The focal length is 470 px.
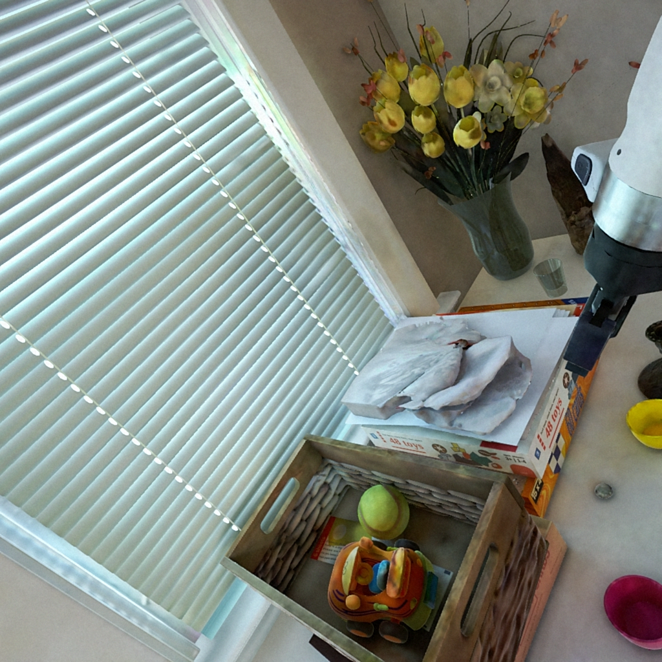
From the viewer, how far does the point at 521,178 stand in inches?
38.64

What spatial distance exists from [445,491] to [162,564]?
359 mm

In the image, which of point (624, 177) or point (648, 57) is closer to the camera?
point (648, 57)

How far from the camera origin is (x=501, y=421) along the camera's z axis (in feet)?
1.830

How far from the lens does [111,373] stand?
55.1 centimetres

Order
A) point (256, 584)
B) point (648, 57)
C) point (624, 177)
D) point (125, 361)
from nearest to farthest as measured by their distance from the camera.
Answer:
1. point (648, 57)
2. point (624, 177)
3. point (256, 584)
4. point (125, 361)

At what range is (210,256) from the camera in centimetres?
63.3

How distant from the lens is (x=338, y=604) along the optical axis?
0.491 meters

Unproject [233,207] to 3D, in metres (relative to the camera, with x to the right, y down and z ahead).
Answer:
(-0.138, -0.175, 0.662)

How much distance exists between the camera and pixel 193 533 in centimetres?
60.2

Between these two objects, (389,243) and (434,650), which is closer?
(434,650)

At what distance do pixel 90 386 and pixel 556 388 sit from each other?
1.840ft

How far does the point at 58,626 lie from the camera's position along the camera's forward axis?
0.486 m

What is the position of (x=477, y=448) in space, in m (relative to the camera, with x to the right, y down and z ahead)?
(0.183, 0.148, 0.583)

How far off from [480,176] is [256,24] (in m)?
0.464

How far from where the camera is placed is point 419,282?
2.921 ft

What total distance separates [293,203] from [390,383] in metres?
0.320

